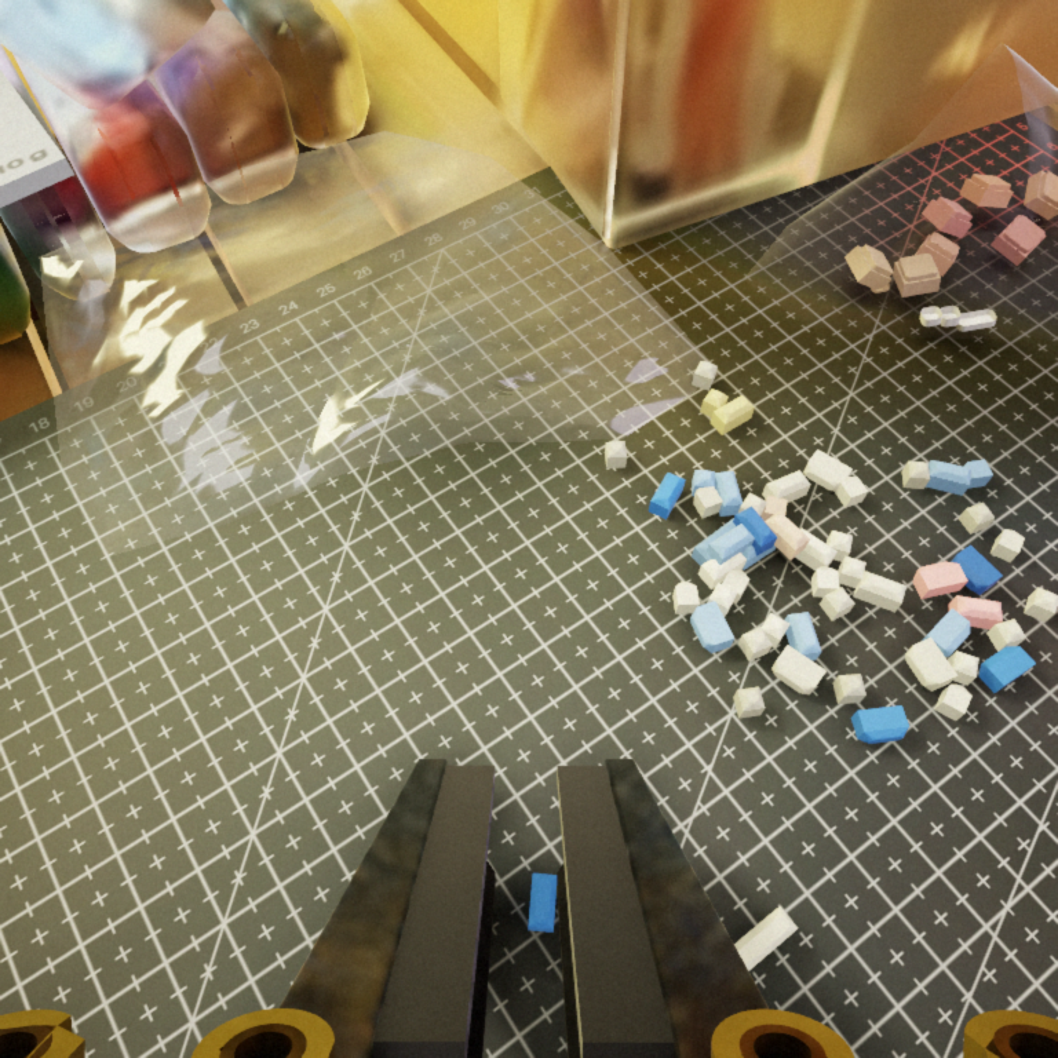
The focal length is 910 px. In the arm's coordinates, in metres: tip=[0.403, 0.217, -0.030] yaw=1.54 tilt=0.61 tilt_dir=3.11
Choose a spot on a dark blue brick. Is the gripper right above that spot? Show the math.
Dark blue brick: at (969, 555)
Going straight down, the gripper lands at: (526, 851)
Offset right in the picture ≈ 0.085 m
Offset up in the picture ≈ 0.054 m
Picture right, in the arm's axes = (cos(yaw), sin(yaw)) = (cos(1.54), sin(1.54)) = (0.031, 1.000)
Picture up, in the arm's axes = (-sin(yaw), cos(yaw)) = (-1.000, 0.031)
Move = offset right × picture right + offset up × picture up = 0.085 × (0.031, 1.000) + 0.054 × (-1.000, 0.031) = (-0.051, 0.087) m
Goal = tip + move = (0.403, 0.217) + (-0.051, 0.087) = (0.352, 0.304) m
Distance to move = √((-0.051)² + 0.087²) = 0.101 m
Lined up (within 0.02 m)? 0.101 ≥ 0.02, so no
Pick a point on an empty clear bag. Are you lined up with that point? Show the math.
Empty clear bag: at (272, 364)
Going straight down, the gripper lands at: (526, 851)
Offset right in the picture ≈ -0.052 m
Offset up in the picture ≈ 0.093 m
Picture right, in the arm's axes = (cos(yaw), sin(yaw)) = (cos(1.54), sin(1.54)) = (0.031, 1.000)
Picture up, in the arm's axes = (-sin(yaw), cos(yaw)) = (-1.000, 0.031)
Move = offset right × picture right + offset up × picture up = -0.052 × (0.031, 1.000) + 0.093 × (-1.000, 0.031) = (-0.095, -0.049) m
Goal = tip + move = (0.403, 0.217) + (-0.095, -0.049) = (0.308, 0.168) m
Distance to move = √((-0.095)² + (-0.049)²) = 0.107 m
Lined up (within 0.02 m)? 0.107 ≥ 0.02, so no
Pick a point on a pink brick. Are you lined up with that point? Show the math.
Pink brick: at (977, 615)
Going straight down, the gripper lands at: (526, 851)
Offset right in the picture ≈ 0.084 m
Offset up in the picture ≈ 0.041 m
Picture right, in the arm's axes = (cos(yaw), sin(yaw)) = (cos(1.54), sin(1.54)) = (0.031, 1.000)
Picture up, in the arm's axes = (-sin(yaw), cos(yaw)) = (-1.000, 0.031)
Move = offset right × picture right + offset up × picture up = 0.084 × (0.031, 1.000) + 0.041 × (-1.000, 0.031) = (-0.038, 0.085) m
Goal = tip + move = (0.403, 0.217) + (-0.038, 0.085) = (0.365, 0.302) m
Distance to move = √((-0.038)² + 0.085²) = 0.093 m
Lined up (within 0.02 m)? 0.093 ≥ 0.02, so no
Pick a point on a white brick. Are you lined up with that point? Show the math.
White brick: at (927, 663)
Going straight down, the gripper lands at: (526, 851)
Offset right in the picture ≈ 0.072 m
Offset up in the picture ≈ 0.031 m
Picture right, in the arm's axes = (cos(yaw), sin(yaw)) = (cos(1.54), sin(1.54)) = (0.031, 1.000)
Picture up, in the arm's axes = (-sin(yaw), cos(yaw)) = (-1.000, 0.031)
Move = offset right × picture right + offset up × picture up = 0.072 × (0.031, 1.000) + 0.031 × (-1.000, 0.031) = (-0.029, 0.073) m
Goal = tip + move = (0.403, 0.217) + (-0.029, 0.073) = (0.374, 0.290) m
Distance to move = √((-0.029)² + 0.073²) = 0.079 m
Lined up (within 0.02 m)? 0.079 ≥ 0.02, so no
